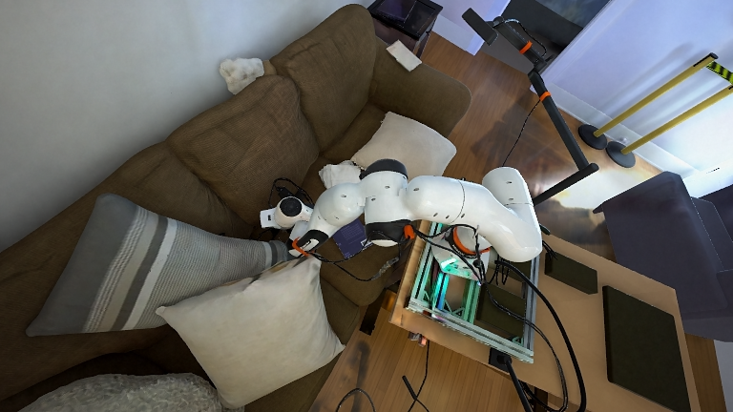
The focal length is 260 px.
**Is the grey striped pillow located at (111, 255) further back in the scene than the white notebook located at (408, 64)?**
No.

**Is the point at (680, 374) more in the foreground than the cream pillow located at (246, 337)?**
No.

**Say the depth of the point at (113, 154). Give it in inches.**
33.1 inches.

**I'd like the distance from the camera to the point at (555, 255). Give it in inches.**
42.2 inches.

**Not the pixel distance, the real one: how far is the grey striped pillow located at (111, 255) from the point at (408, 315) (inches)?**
33.1 inches.

